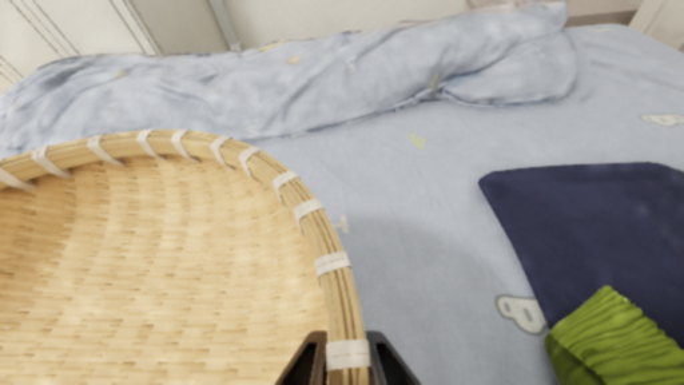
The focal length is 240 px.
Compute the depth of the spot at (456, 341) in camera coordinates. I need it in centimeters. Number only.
22.8

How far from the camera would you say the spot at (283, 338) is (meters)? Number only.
0.127

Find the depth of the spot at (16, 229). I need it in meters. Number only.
0.164

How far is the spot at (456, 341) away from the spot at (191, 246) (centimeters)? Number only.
24.3

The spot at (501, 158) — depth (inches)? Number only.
14.8

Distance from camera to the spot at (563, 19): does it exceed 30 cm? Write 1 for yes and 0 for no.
1

